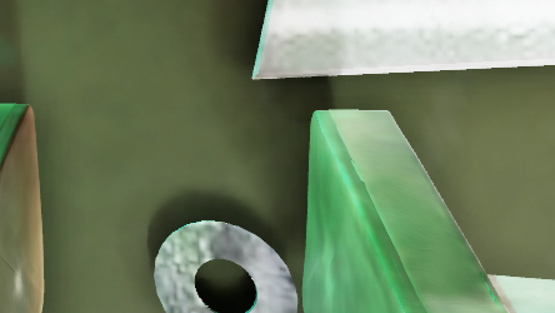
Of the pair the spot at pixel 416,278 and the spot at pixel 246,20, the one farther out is the spot at pixel 246,20.
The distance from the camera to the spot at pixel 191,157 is 10.2 centimetres.
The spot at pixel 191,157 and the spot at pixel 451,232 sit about 3.8 centimetres from each other.
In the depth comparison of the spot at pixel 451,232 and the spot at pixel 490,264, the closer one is the spot at pixel 451,232.
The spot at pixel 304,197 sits 10.3 centimetres from the camera.
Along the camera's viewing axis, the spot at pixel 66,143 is 10.1 centimetres out.
